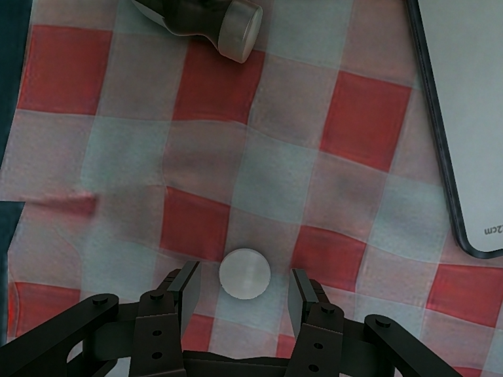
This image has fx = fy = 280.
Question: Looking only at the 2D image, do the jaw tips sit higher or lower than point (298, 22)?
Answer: Lower.

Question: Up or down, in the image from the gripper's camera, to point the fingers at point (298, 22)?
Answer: Up.

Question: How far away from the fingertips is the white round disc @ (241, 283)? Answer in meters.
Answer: Around 0.013 m.

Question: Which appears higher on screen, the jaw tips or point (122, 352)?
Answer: The jaw tips.

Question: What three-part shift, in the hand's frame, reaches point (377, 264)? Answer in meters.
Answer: Right 0.077 m, up 0.005 m and forward 0.019 m.

